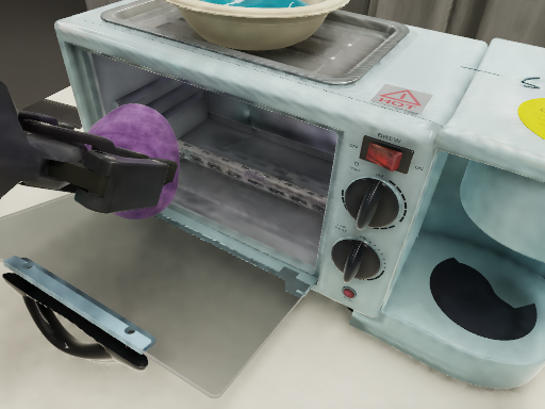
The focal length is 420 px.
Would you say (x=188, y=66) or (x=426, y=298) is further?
(x=426, y=298)

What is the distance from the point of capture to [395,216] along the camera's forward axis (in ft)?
0.891

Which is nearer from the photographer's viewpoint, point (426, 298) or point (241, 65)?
point (241, 65)

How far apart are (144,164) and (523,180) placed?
0.205m

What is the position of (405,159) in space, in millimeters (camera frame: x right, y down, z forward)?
(77, -26, 246)

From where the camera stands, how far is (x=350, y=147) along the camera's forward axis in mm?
264

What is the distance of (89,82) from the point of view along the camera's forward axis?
0.374 meters

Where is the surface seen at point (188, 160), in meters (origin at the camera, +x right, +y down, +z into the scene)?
(-0.096, -0.051, 0.487)

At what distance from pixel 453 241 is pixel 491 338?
4.01 inches

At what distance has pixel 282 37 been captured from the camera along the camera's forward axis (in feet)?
1.040

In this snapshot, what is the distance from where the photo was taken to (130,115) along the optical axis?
295 mm

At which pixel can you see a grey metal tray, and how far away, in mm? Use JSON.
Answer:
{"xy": [341, 56], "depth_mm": 333}

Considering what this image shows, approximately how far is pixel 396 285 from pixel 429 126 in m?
0.161

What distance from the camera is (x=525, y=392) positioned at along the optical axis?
33.4 cm

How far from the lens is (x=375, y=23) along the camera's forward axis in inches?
14.64

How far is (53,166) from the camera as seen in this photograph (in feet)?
0.687

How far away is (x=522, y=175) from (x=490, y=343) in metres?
0.156

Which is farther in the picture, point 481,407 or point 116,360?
point 481,407
